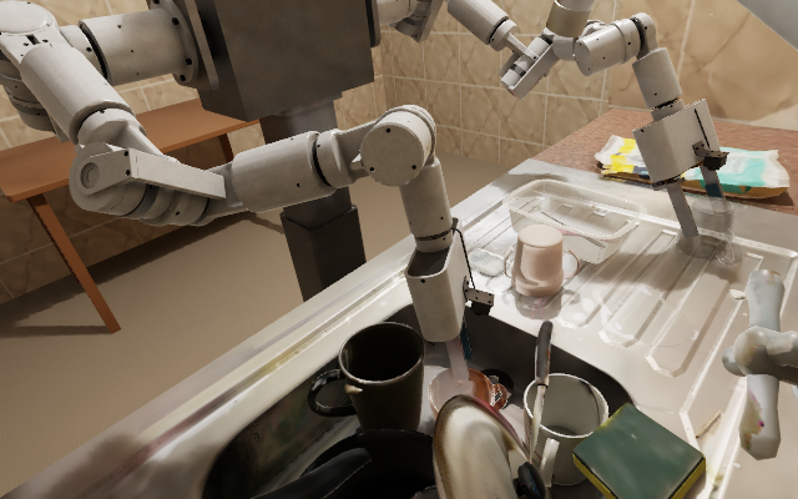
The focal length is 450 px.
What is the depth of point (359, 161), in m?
0.417
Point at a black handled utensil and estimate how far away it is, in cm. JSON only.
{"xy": [546, 343], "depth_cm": 60.4}
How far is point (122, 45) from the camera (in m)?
0.648
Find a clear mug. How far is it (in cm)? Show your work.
Location: (720, 235)
Edge pixels: (706, 260), (720, 198)
Span in pixels = sqrt((720 - 706)^2 + (260 - 198)^2) = 64 px
Physical span ≈ 10.2 cm
Depth = focal length * physical span / span in pixels = 450 * 10.2 / 64 = 71.7 cm
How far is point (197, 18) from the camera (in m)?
0.677
